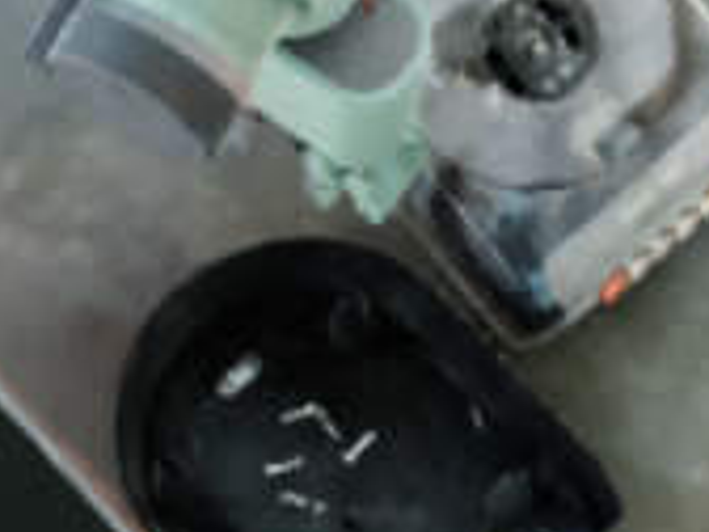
**Estimate the distance from the camera to point (550, 10). (in meters)**
1.43

**From where this photo was taken, how far away is the black base cover seen at (483, 529), in meters?**
1.46

**From this vantage point, how far off is point (65, 31), in meters?**
1.04

**From this vantage point, how far off is point (331, 399), in meters?**
1.47

**Camera-to-point (145, 466) range, in meters?**
1.46

